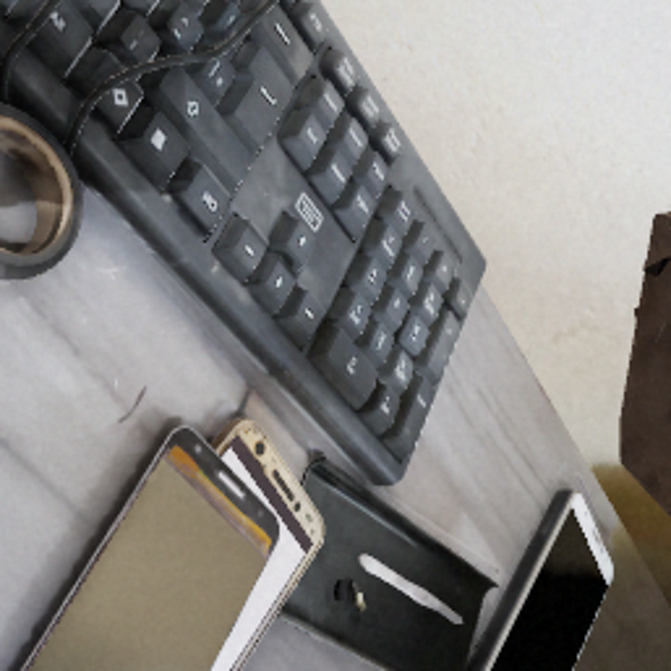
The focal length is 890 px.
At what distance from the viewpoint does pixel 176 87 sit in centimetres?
28.9

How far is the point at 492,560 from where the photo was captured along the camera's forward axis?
478 mm

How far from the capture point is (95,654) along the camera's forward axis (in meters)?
0.27

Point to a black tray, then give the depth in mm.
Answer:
[348,510], 384 mm

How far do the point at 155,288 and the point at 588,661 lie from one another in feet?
1.30

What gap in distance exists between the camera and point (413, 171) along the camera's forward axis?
40.3 centimetres

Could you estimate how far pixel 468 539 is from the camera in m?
0.46

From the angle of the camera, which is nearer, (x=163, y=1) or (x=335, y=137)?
(x=163, y=1)

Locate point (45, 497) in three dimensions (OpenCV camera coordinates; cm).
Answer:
(-9.2, 5.1, 27.2)

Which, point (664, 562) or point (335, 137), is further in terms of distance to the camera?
point (664, 562)

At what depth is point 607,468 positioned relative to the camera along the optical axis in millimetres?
697

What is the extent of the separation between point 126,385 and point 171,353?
0.90 inches

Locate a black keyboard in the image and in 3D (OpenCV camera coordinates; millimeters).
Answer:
[249,131], at (-31, -71, 314)

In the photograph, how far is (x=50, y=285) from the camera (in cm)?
27.8

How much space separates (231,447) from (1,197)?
12.0cm

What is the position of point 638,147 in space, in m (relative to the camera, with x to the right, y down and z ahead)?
(0.154, -0.096, 0.483)

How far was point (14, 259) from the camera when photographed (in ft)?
0.82

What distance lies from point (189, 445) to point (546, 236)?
1.039ft

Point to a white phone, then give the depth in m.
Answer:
(549, 646), 0.496 m
